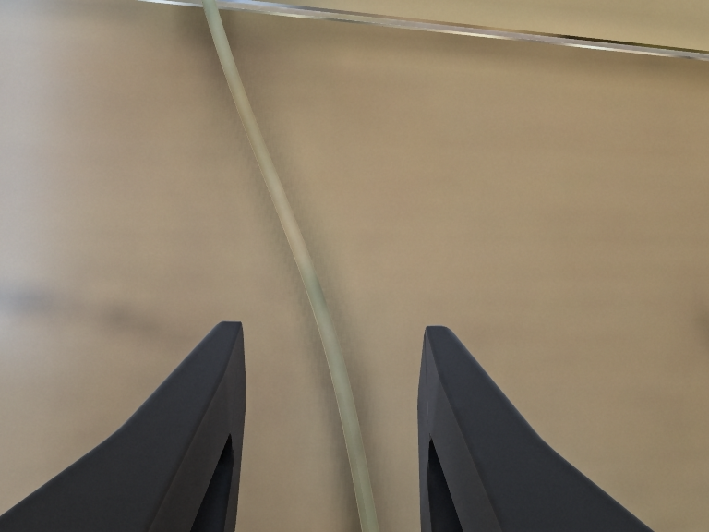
[request] Point (x=304, y=268) vs point (x=509, y=450): is the first one nearer the camera?
[reply] nope
[request] Please tell me the depth of point (x=427, y=370) as seen from the camera. Give it in metres. Roughly is fine. Just the number.
[reply] 0.11
[request] Estimate the camera's range to point (x=534, y=451). Give it in metres. Roughly is fine. Just the number.
[reply] 0.08
[request] Farther one, point (x=188, y=369) or point (x=613, y=512)?
[reply] point (x=188, y=369)
[request] Give me the depth of point (x=133, y=503). Give it in metres. Roughly is fine. Just the number.
[reply] 0.07
[request] I want to know how far point (x=133, y=503) is from point (x=188, y=369). Give it in metres. Roughly is fine. Just the number.
[reply] 0.03
